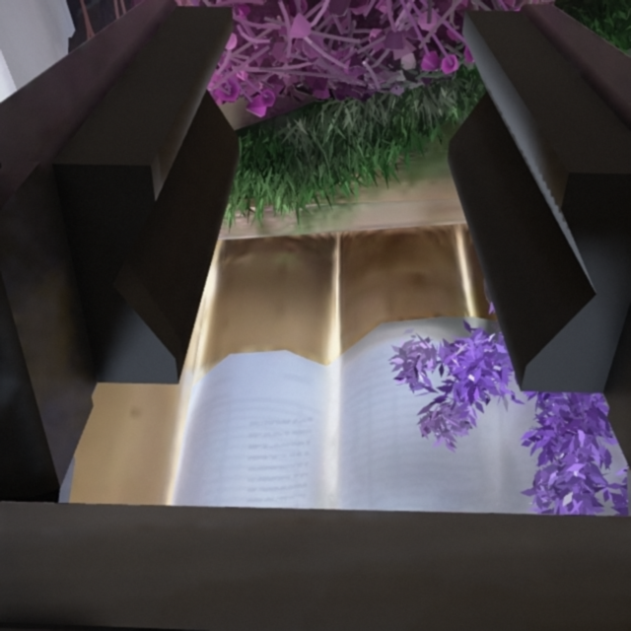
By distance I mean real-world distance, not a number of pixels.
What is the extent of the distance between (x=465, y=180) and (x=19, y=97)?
0.056 metres

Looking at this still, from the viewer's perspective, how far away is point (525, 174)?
0.270ft

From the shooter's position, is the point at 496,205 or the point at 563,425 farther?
the point at 563,425

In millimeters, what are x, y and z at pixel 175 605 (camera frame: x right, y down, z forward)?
(-5, 10, 25)

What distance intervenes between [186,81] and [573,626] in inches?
2.43

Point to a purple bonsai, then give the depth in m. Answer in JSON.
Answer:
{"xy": [570, 425], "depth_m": 0.223}

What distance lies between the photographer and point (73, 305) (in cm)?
6.1

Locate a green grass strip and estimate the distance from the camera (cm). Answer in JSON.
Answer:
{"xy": [283, 162], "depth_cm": 35.7}

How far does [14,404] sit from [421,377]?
0.764 ft

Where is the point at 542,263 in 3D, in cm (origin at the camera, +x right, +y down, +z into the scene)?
(2.2, -0.5, 7.1)

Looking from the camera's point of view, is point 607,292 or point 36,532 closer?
point 36,532

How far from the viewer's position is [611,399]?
0.213ft

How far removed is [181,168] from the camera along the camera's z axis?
8.5 cm

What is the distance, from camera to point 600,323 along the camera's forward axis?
6.3 cm

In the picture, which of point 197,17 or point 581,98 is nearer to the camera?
point 581,98

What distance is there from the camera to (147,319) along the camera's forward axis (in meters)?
0.064

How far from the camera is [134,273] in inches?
2.58

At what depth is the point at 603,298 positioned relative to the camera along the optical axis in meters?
0.061
